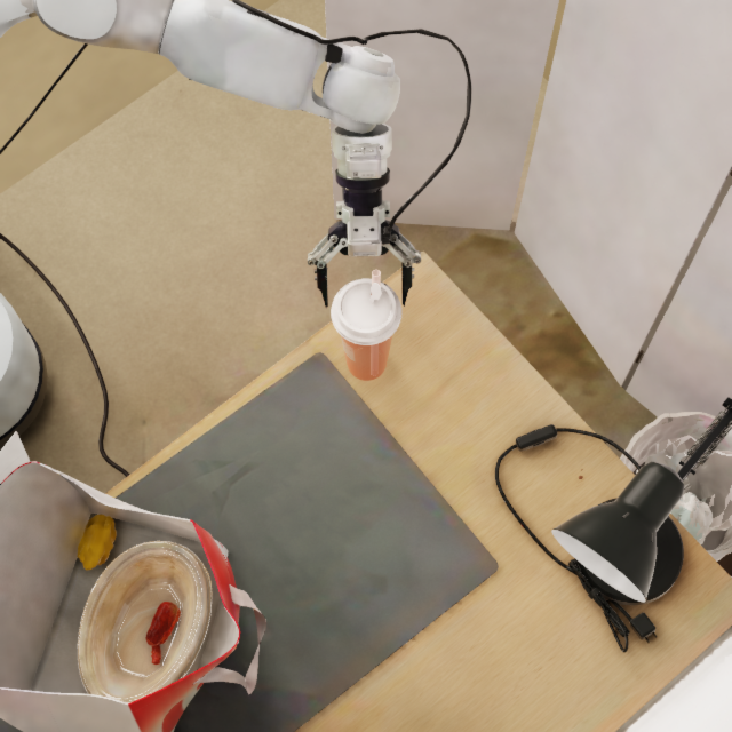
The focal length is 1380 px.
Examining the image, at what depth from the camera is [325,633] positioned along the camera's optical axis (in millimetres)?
1817

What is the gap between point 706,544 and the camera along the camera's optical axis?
2.52 metres

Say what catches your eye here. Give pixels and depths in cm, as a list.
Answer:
- bundled power cable [607, 610]: 181.5 cm
- black desk lamp [650, 544]: 143.0 cm
- cup lid [359, 310]: 178.3 cm
- black power cord [532, 438]: 189.3 cm

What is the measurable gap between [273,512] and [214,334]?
95.1cm

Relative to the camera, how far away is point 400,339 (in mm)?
1971

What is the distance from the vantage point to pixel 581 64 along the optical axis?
2.17 metres

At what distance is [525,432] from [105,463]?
3.447ft

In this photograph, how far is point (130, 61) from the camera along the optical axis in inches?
118.38

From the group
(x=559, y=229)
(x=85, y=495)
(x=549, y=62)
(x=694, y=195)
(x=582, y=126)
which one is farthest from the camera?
(x=549, y=62)

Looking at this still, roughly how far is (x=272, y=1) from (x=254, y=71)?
1.48 meters

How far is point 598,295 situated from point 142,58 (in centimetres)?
115.0

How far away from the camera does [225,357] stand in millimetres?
2753

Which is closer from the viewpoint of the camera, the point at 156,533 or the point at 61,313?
the point at 156,533

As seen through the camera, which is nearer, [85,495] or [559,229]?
[85,495]

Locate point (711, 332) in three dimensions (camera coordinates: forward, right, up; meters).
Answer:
(2.291, 0.576, 0.056)

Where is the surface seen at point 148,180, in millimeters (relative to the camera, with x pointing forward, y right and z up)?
(2898, -459, 391)

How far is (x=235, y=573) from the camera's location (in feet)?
6.05

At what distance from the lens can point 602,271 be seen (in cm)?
251.9
